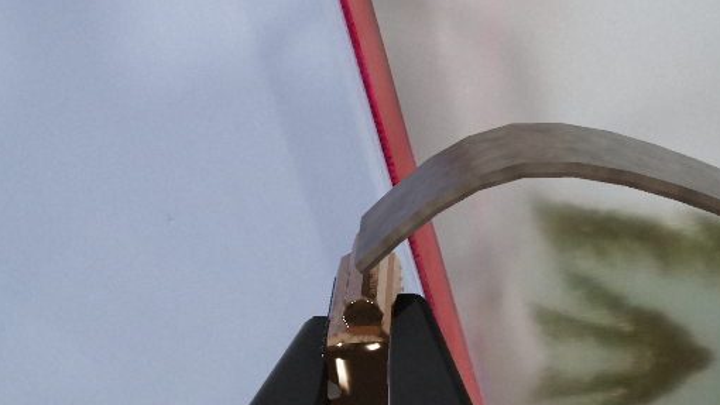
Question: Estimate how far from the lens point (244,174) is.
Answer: 19.1 cm

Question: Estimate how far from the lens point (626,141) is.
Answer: 9.7 cm

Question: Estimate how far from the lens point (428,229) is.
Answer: 18.5 cm

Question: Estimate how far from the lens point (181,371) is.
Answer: 21.0 cm

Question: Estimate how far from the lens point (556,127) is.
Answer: 9.8 cm

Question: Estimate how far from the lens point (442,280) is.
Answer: 18.9 cm

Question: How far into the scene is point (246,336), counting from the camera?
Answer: 20.6 cm

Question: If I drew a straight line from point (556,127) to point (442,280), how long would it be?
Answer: 9.4 cm

